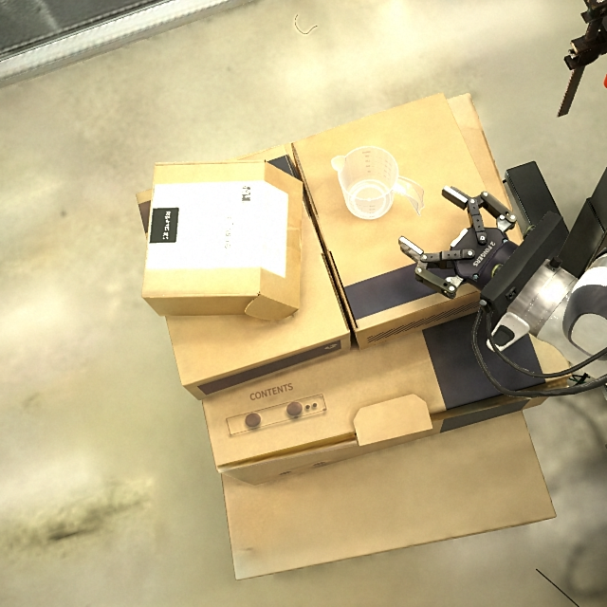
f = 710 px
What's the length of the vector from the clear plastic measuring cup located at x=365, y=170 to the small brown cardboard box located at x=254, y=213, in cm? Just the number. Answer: 18.4
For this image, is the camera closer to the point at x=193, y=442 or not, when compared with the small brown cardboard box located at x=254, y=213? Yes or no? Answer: No
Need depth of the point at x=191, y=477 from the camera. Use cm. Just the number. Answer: 166.2
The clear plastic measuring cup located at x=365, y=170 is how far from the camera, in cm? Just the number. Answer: 102.9
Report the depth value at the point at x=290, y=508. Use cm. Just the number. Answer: 127.9
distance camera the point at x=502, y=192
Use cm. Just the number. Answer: 114.1
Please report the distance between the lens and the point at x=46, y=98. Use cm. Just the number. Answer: 208.2
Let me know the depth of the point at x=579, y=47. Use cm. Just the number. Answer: 100.3
